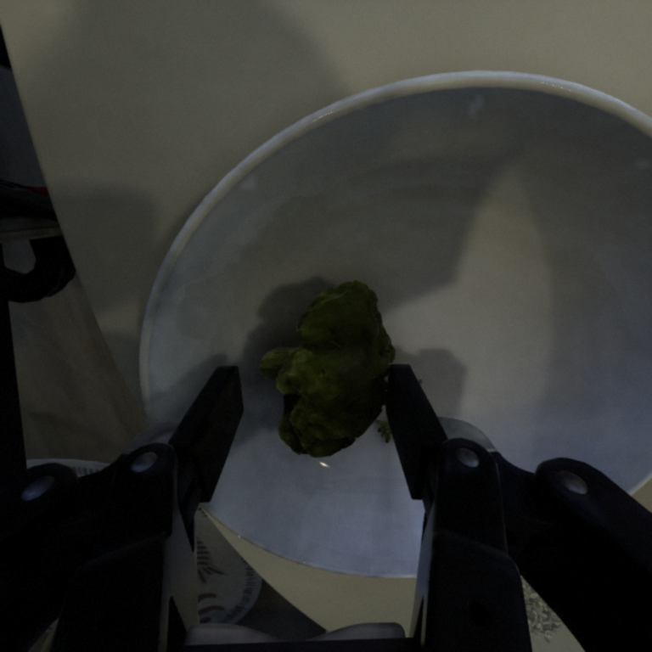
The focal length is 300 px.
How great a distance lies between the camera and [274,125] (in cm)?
11.0

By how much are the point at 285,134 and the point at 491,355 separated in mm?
125

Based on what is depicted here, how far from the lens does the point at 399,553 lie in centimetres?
13.7

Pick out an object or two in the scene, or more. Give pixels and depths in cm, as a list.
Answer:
- food (359, 353): 9.4 cm

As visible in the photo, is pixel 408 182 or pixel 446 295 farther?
pixel 446 295

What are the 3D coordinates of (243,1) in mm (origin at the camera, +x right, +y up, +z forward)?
(-27, 105, 96)

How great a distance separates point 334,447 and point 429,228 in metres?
0.089

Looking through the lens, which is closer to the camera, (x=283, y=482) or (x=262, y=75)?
(x=262, y=75)

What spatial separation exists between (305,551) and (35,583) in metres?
0.096

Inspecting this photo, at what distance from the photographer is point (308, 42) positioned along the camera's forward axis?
0.329 ft

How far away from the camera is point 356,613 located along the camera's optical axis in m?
0.252

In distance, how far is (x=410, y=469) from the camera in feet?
0.267

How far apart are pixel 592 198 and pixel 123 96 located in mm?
159

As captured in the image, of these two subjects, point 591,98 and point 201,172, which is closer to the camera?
point 591,98

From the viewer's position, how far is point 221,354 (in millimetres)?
119

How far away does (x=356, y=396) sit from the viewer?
9.8cm

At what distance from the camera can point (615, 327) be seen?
0.109 metres

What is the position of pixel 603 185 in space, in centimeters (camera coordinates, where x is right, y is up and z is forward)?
(7.7, 3.9, 8.2)
